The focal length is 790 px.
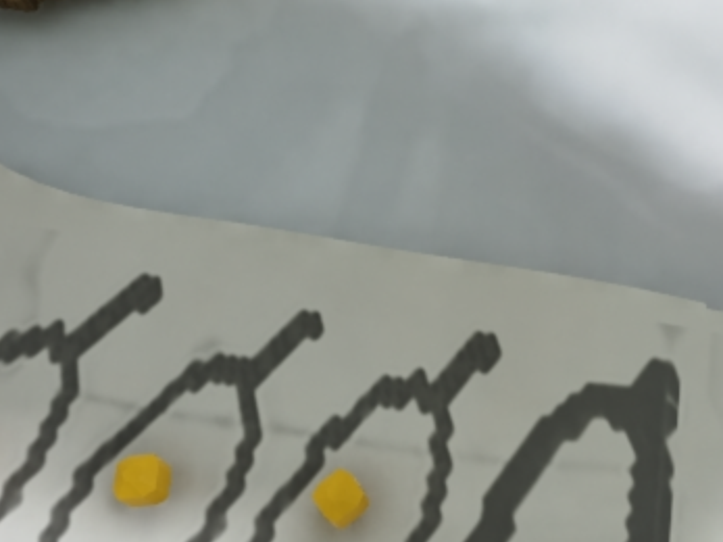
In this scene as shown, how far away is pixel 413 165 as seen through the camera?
0.190 m

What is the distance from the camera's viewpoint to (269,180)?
195 millimetres

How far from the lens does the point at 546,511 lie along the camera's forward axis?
14.5 centimetres

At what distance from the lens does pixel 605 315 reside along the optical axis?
160mm

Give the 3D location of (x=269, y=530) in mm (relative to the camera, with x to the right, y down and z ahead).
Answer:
(-15, 46, 154)

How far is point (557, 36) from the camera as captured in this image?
0.201 meters

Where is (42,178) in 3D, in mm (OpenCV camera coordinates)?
(-73, -23, 206)

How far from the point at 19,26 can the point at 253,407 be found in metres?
0.135

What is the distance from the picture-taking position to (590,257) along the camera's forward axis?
0.557ft

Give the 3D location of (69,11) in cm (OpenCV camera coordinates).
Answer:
(-7.8, -7.2, 23.3)

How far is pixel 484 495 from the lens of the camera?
0.488ft

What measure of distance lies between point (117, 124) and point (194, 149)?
0.022 metres

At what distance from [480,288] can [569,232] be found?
0.082 ft

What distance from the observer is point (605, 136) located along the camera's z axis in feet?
0.603

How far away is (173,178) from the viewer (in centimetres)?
20.0
